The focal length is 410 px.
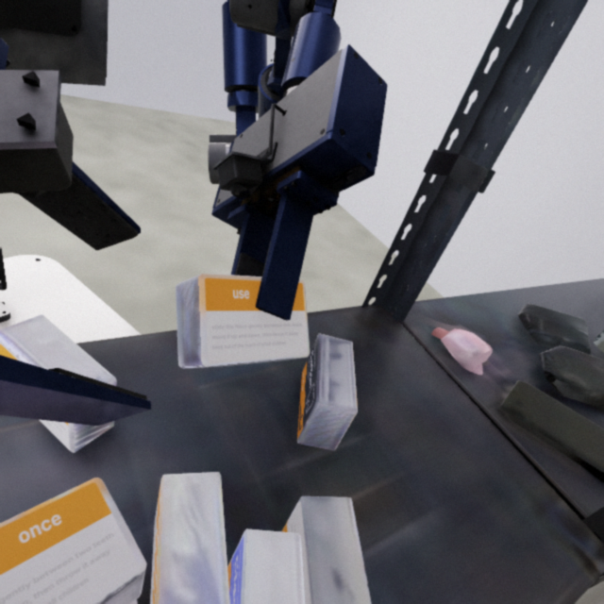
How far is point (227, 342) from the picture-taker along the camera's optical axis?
0.253 metres

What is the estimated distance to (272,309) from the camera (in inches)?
10.66

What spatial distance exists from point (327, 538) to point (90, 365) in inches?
7.56

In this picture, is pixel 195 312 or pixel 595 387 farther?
pixel 595 387

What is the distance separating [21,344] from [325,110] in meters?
0.260

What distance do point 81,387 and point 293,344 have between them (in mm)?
162

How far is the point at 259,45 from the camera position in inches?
23.70

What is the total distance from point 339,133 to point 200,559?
0.838ft

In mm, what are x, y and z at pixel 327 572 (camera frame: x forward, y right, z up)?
(225, 14, -148)

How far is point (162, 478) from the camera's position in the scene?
0.240 metres

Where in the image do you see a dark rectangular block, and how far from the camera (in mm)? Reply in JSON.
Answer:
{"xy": [557, 415], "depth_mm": 471}

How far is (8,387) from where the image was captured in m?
0.117

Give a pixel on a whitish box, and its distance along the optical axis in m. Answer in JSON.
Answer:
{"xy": [193, 551], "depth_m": 0.214}

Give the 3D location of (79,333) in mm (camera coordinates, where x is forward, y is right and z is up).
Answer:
(873, -472, -67)

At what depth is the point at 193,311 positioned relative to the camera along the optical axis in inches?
9.80

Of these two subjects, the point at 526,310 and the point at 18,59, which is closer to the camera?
the point at 18,59

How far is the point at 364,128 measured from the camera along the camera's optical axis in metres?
0.279

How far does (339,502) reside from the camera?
25.9cm

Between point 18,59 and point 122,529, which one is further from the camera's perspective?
point 18,59
